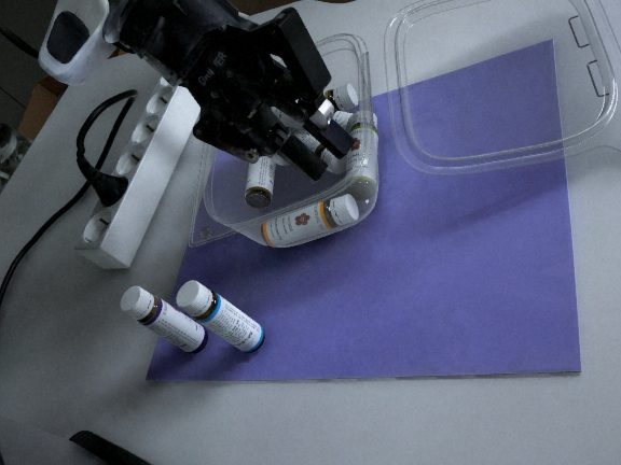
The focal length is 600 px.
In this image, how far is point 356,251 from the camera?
1.476 ft

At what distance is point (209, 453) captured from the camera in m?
0.42

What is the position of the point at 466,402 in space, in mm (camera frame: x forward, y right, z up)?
(349, 89, -97)

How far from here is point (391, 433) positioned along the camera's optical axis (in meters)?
0.36

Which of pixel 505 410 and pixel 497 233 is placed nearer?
pixel 505 410

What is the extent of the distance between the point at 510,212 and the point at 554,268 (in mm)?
52

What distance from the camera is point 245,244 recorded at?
52.0 centimetres

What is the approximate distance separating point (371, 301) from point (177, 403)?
0.17m

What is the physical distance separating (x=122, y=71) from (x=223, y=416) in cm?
62.1

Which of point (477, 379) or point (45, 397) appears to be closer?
point (477, 379)

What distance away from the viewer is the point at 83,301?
609 mm

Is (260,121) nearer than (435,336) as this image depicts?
No

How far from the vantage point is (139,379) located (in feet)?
1.65

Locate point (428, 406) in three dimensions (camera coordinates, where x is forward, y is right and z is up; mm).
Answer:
(359, 69, -103)

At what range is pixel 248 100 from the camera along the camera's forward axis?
438mm

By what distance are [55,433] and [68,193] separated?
0.34 m

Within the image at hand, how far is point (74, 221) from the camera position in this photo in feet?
2.33
